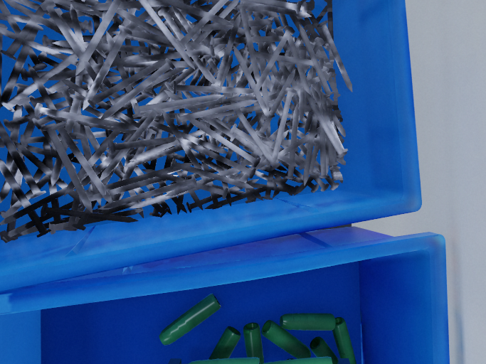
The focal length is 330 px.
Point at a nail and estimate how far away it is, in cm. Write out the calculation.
Position in the image: (124, 102)
Endpoints: (108, 117), (171, 62)
Size in the image = sqrt((171 - 108)^2 + (117 - 62)^2) = 84 px
Actual size ≈ 2.8 cm
Distance = focal length * actual size / size in the image = 330 * 2.8 / 84 = 11.0 cm
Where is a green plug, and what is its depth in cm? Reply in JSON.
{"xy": [228, 341], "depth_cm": 13.0}
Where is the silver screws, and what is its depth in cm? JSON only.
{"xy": [43, 167], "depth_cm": 11.2}
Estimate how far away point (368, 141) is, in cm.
12.9
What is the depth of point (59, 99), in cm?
12.0
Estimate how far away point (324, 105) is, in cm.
13.6
